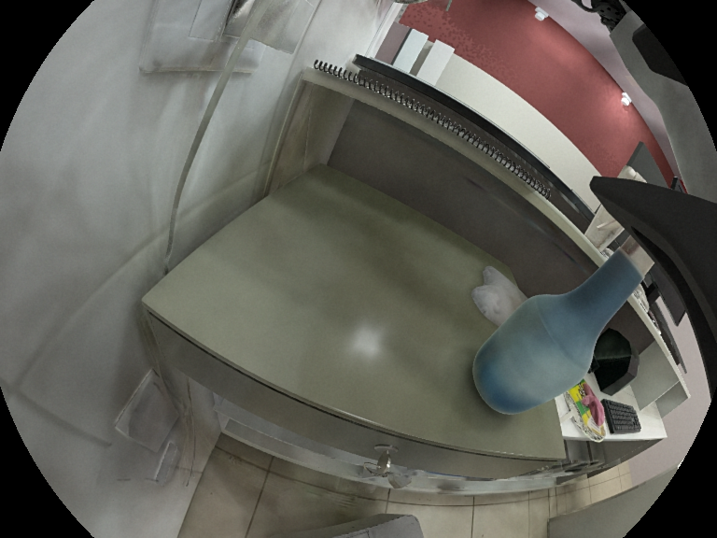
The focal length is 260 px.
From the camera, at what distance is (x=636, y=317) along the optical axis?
627 millimetres

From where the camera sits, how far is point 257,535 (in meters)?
0.521

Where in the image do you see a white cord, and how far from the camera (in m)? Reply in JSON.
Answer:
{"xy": [221, 85], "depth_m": 0.077}

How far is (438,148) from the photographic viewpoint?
518 mm

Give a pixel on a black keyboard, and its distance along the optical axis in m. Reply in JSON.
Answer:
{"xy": [611, 407], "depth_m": 0.457}

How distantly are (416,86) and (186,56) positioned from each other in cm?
40.1

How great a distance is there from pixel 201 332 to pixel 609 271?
31.1 centimetres

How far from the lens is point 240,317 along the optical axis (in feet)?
0.597

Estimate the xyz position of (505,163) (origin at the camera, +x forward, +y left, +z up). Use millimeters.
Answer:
(232, -157, 112)

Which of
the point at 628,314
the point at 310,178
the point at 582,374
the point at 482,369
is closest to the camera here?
the point at 582,374

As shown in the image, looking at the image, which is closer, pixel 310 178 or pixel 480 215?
pixel 310 178

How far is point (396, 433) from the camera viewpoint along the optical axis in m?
0.166

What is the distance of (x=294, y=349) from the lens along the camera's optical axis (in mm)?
183

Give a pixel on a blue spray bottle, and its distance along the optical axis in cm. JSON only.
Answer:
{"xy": [554, 358], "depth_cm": 15.1}

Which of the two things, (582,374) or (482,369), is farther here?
(482,369)

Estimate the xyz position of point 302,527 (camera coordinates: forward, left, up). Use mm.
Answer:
(609, 210, -961)

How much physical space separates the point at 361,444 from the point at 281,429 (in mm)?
489

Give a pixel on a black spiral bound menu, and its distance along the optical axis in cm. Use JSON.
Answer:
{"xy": [521, 176], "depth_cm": 24.0}

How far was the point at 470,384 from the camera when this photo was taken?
22.6cm

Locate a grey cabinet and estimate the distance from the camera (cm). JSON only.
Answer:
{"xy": [324, 266], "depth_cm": 26.5}

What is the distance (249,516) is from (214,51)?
3.827 ft

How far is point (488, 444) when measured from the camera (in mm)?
178
